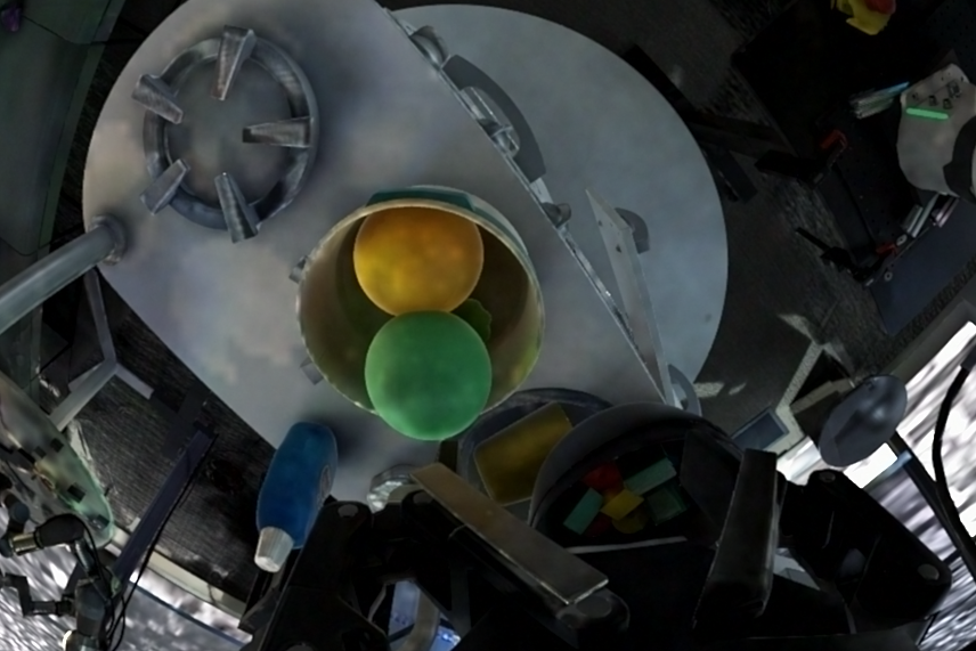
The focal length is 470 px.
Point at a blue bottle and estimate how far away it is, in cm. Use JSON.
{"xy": [299, 479], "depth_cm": 32.3}
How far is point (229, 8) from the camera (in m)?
0.201
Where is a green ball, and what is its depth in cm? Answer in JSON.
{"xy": [415, 355], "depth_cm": 20.2}
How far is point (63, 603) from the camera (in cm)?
108.8
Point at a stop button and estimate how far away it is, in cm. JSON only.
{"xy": [860, 6], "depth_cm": 33.3}
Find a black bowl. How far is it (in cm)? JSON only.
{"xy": [590, 432], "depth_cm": 30.2}
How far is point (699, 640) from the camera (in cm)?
6.5
